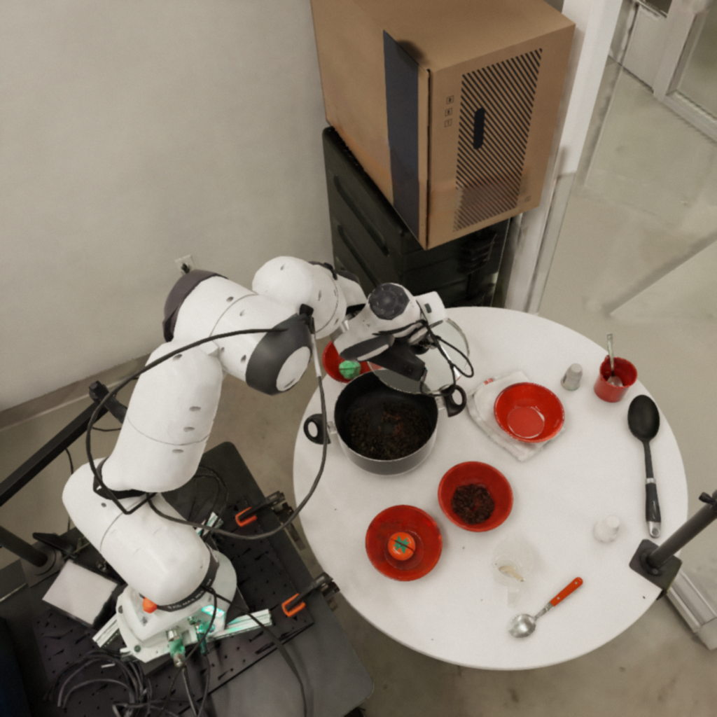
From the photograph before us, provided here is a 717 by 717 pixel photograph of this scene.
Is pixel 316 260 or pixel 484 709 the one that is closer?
pixel 484 709

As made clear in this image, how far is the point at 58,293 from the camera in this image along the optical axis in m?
2.127

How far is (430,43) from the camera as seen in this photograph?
4.162 feet

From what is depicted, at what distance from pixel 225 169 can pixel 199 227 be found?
239 millimetres

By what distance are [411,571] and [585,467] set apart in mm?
477

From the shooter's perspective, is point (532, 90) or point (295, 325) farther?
point (532, 90)

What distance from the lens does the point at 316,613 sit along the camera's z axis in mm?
1184

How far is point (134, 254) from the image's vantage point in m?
2.141

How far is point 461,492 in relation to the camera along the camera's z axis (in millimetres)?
1428

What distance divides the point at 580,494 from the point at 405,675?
0.879m

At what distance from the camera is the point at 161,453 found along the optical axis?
30.93 inches

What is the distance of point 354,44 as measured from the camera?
1.491 metres

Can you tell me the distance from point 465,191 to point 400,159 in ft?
0.579

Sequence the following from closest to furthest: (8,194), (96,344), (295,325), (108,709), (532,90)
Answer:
1. (295,325)
2. (108,709)
3. (532,90)
4. (8,194)
5. (96,344)

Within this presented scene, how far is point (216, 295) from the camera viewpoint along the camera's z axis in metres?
0.817

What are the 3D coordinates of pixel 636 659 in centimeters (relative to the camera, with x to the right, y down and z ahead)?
(83.0, 90.0, 187.1)

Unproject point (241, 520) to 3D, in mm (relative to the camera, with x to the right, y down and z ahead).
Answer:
(-238, 331, 1276)

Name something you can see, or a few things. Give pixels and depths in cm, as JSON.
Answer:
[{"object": "light grey rectangular slab", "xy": [91, 590], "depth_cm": 118.7}, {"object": "red bowl", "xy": [522, 421], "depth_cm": 152.6}, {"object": "clear container", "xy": [520, 552], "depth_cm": 131.7}, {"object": "black serving spoon", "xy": [648, 414], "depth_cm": 150.0}, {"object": "black pot", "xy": [357, 397], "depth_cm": 157.2}]
